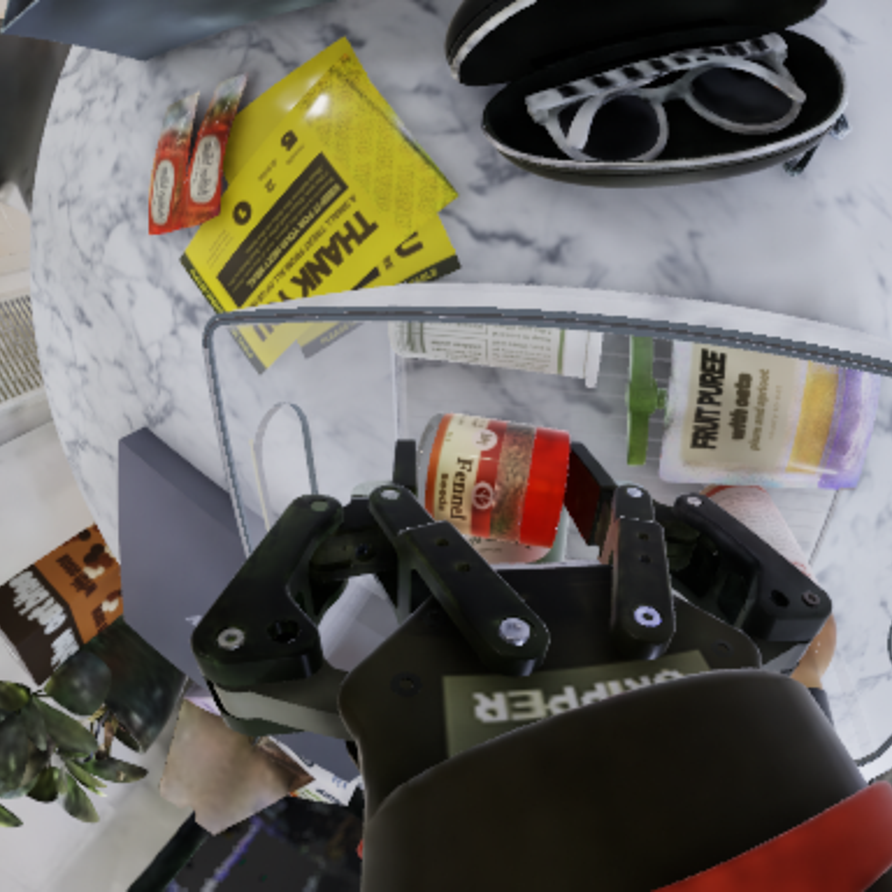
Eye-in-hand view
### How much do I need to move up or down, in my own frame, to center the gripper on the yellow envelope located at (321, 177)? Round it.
Up by 12 centimetres

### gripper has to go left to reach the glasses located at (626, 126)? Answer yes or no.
No

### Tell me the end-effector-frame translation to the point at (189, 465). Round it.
Left by 19 centimetres, then down by 7 centimetres, then forward by 13 centimetres

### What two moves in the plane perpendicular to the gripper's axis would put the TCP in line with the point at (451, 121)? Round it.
Left by 1 centimetre, then up by 14 centimetres

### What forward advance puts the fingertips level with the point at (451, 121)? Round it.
About 7 centimetres

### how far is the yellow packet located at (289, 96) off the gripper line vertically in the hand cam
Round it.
Up by 17 centimetres

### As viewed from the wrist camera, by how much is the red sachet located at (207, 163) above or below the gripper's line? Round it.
Up by 14 centimetres

